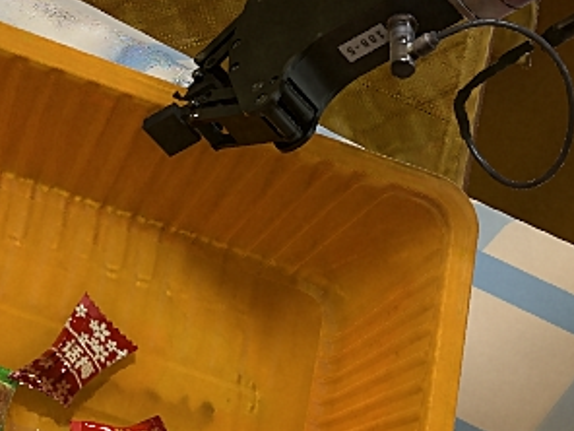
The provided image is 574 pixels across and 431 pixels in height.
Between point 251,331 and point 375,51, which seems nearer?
point 375,51

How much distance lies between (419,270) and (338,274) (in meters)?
0.044

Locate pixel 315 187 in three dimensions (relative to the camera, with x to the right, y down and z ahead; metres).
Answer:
(0.012, -0.012, 1.025)

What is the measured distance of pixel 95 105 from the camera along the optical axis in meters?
0.998

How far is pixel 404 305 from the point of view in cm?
102.6

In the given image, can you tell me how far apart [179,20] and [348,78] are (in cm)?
94.6

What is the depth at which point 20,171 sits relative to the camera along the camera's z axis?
3.360ft

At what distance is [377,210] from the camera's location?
1034 millimetres

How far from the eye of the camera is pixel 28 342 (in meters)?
0.995

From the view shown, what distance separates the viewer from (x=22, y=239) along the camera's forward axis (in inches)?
39.97

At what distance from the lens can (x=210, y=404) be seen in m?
1.015

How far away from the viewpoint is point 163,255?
1.039 meters

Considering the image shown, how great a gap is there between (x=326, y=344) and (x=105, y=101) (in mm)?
148

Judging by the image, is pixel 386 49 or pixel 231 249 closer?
pixel 386 49

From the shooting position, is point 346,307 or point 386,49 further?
point 346,307

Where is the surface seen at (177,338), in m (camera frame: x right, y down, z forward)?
(-0.046, 0.052, 1.024)

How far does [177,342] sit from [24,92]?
12.5 centimetres
